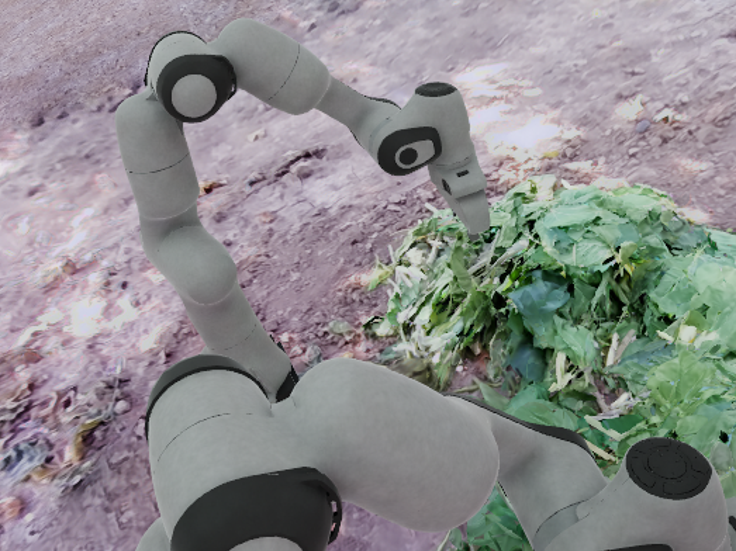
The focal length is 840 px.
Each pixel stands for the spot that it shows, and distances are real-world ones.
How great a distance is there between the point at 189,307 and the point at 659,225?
0.87 meters

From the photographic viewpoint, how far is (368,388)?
2.065ft

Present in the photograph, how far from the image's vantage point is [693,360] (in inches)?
52.41

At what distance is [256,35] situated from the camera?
49.72 inches

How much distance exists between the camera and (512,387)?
4.977 feet

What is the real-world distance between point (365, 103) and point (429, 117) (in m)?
0.14

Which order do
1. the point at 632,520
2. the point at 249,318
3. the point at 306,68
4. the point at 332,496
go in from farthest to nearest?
the point at 249,318, the point at 306,68, the point at 632,520, the point at 332,496

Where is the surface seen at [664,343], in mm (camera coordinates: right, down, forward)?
(479, 109, 1454)

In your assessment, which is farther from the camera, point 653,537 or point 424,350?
point 424,350

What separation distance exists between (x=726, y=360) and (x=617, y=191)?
508 millimetres

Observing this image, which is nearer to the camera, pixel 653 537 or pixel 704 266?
pixel 653 537

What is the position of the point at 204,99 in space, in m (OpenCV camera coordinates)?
(-0.241, -0.260, 1.212)

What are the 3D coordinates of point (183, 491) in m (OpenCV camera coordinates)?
(-0.127, 0.148, 0.577)

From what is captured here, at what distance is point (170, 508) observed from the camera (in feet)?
1.91

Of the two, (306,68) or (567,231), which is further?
(567,231)

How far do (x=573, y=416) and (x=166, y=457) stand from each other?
0.94 m

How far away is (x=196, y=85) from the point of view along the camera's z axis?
1.20 meters

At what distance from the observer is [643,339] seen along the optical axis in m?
1.51

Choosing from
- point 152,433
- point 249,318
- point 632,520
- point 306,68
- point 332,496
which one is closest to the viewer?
point 332,496

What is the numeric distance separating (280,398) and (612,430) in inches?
23.41

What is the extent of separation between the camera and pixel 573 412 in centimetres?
143.7

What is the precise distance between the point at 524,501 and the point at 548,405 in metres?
0.60

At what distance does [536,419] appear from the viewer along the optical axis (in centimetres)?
142.9
